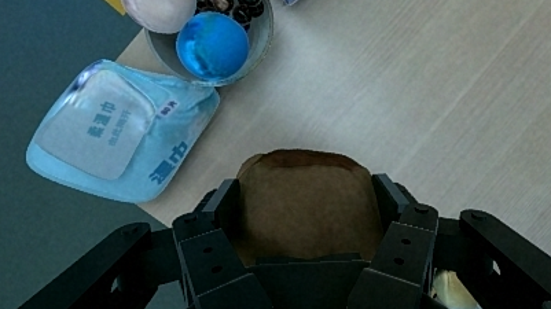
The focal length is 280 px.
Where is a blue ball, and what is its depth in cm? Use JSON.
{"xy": [197, 46], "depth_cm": 23.2}
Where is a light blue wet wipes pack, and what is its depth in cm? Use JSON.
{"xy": [129, 122], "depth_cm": 26.7}
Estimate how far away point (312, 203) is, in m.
0.123
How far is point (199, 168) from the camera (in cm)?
31.6
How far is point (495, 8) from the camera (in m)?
0.326
